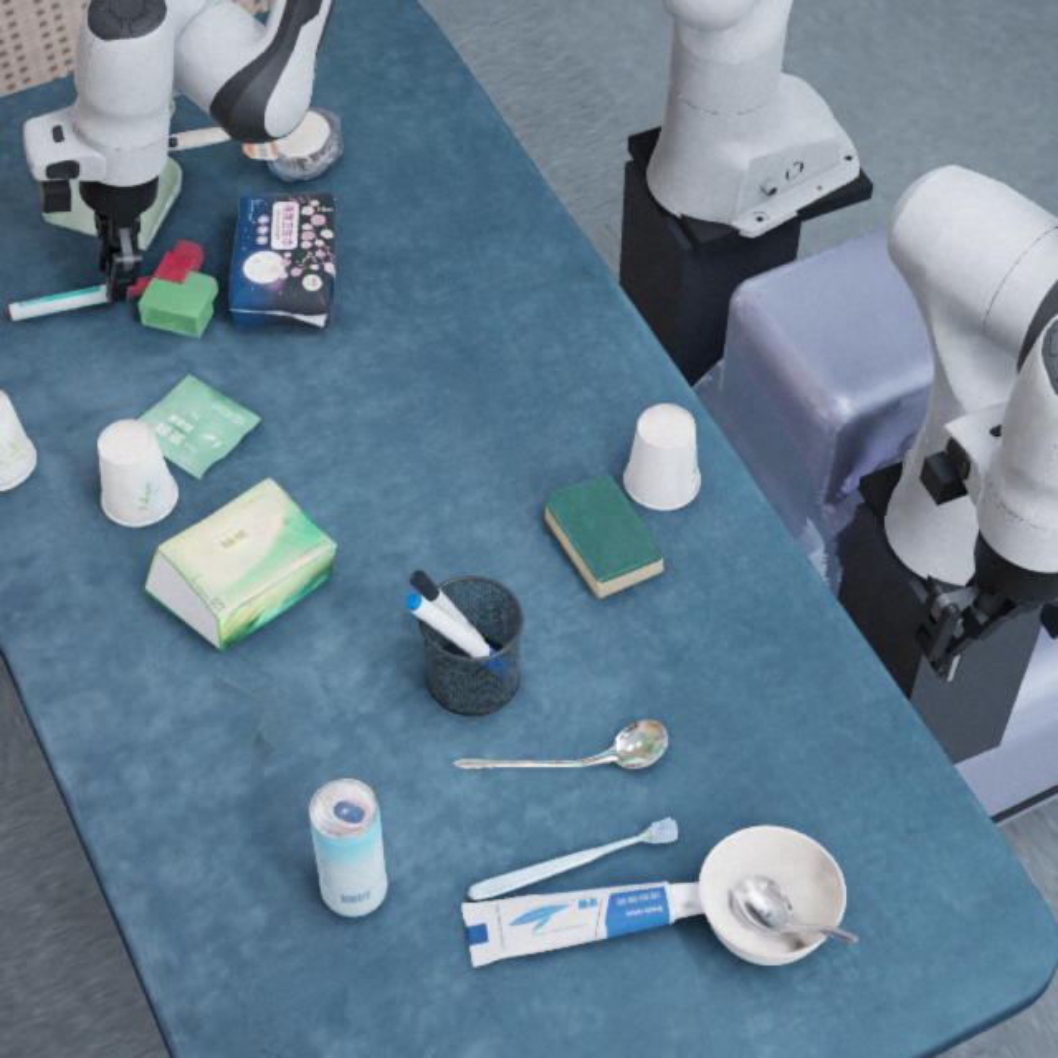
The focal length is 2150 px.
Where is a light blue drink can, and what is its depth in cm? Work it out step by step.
Pixel: (356, 860)
Endpoints: (315, 852), (381, 842)
Size in the image = √((381 − 315)² + (852 − 842)²) = 67 px
Physical size ≈ 5.2 cm
Distance = focal length × physical size / size in the image = 2150 × 5.2 / 67 = 166.9 cm
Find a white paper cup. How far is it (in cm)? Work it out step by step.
Pixel: (663, 455)
Endpoints: (662, 403), (662, 510)
Size in the image = 510 − 403 = 107 px
Physical size ≈ 10.3 cm
Distance = focal length × physical size / size in the image = 2150 × 10.3 / 107 = 207.0 cm
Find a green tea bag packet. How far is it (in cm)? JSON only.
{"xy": [207, 415], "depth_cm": 208.0}
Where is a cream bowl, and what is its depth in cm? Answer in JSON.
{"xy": [792, 868], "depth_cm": 178.5}
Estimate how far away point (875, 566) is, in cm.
204.0
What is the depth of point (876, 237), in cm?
219.1
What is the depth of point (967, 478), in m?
1.45
